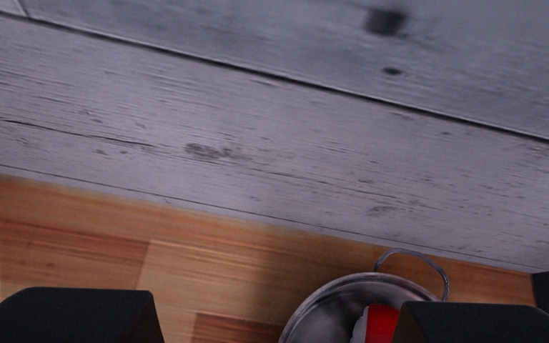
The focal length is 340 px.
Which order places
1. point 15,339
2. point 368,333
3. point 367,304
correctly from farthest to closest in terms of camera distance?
point 367,304 > point 368,333 > point 15,339

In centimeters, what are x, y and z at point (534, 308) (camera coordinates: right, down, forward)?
(3.5, 1.8, 4.6)

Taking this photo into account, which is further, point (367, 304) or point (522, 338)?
point (367, 304)

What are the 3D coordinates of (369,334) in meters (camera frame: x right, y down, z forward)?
(0.042, 0.072, 0.151)

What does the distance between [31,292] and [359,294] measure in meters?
0.165

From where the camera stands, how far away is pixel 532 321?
0.043m

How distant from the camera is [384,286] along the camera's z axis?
0.169 m

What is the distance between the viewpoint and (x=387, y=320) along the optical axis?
0.158m

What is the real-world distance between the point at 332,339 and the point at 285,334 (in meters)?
0.040

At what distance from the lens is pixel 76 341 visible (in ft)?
0.128

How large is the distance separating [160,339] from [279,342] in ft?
0.333

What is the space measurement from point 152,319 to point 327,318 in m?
0.146

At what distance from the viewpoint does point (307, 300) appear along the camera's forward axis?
0.150 meters

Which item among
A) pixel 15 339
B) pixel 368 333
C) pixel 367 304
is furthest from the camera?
pixel 367 304

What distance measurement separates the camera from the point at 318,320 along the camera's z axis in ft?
0.575

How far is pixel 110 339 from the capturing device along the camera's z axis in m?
0.039

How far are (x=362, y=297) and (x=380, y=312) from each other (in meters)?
0.022

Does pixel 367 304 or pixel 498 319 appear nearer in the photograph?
pixel 498 319

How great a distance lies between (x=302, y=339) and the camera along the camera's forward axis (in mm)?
170

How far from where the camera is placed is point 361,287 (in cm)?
17.6

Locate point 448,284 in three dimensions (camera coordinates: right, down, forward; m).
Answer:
(0.085, 0.055, 0.168)

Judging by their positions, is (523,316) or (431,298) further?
(431,298)

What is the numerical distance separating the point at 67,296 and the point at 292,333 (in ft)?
0.474
